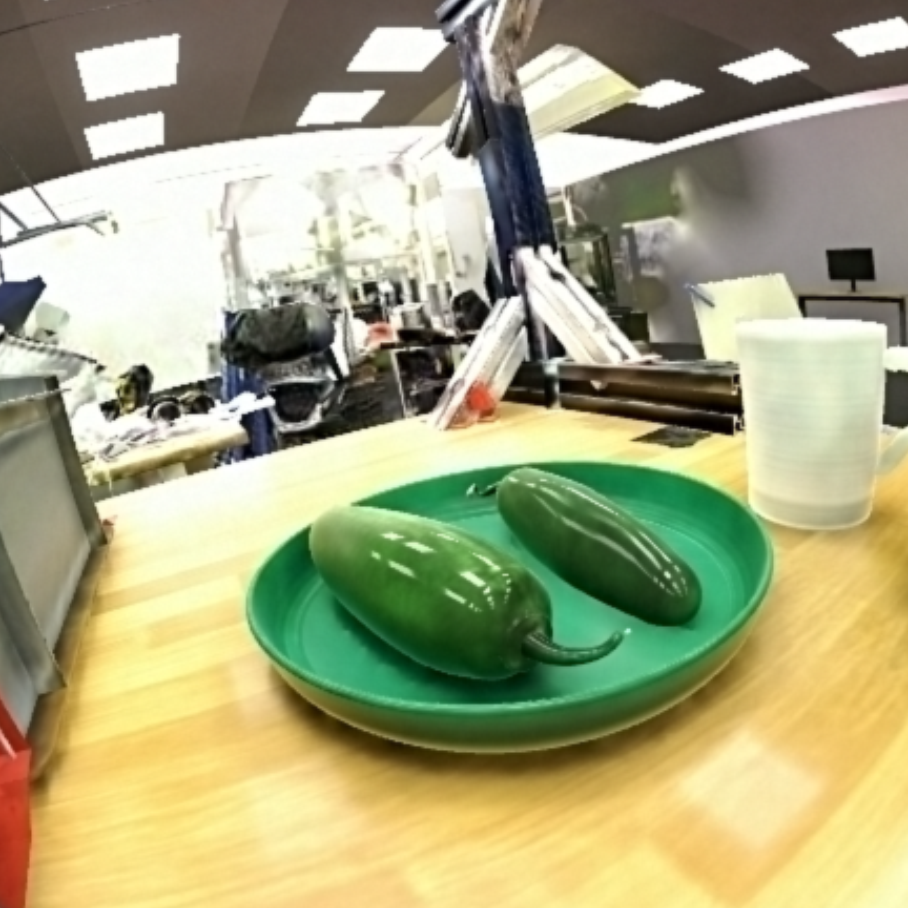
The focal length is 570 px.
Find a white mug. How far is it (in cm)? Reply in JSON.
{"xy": [839, 417], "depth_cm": 16.7}
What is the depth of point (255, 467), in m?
0.50
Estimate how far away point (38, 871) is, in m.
0.10
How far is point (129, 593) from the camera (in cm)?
27.1
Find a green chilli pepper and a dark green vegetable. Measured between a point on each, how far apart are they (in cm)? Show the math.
Green chilli pepper: at (415, 570), depth: about 15.4 cm
Dark green vegetable: at (600, 537), depth: about 18.1 cm
Offset in the image plane: about 6.5 cm
Depth offset = 18.1 - 15.4 = 2.7 cm
Distance = sqrt(offset in the image plane^2 + depth offset^2) = sqrt(6.5^2 + 2.7^2) = 7.0 cm
